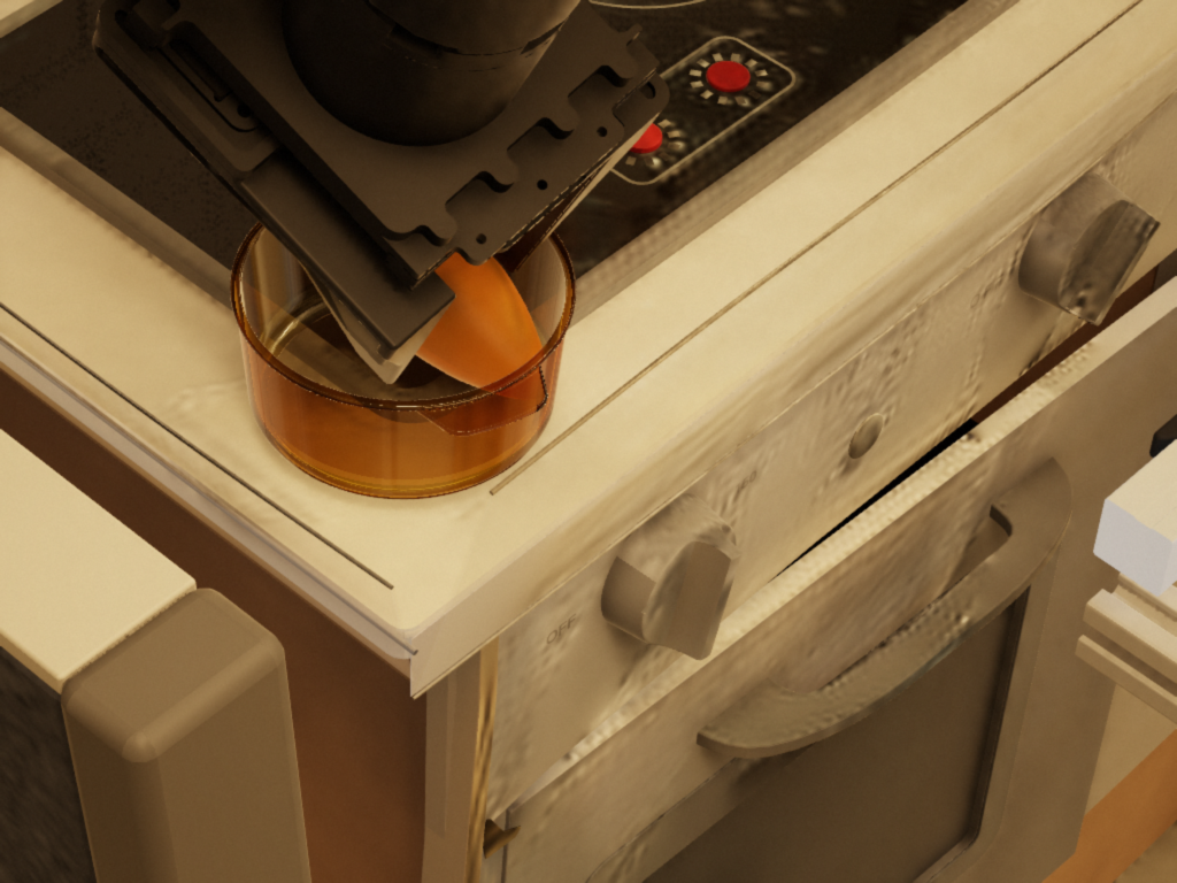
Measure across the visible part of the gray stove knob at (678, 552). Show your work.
Physical size ~ 4.1 cm
Edge pixels: (649, 643), (697, 495)
Size in pixels = sqrt((697 - 649)**2 + (643 - 495)**2) = 156 px
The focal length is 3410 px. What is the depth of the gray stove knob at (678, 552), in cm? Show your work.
Distance from the camera = focal length * physical size / size in pixels = 3410 * 4.1 / 156 = 89.6 cm
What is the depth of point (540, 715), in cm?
91.4
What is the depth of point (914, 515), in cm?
102.0
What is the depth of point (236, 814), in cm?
48.6
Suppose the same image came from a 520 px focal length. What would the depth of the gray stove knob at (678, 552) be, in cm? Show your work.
Distance from the camera = focal length * physical size / size in pixels = 520 * 4.1 / 156 = 13.7 cm
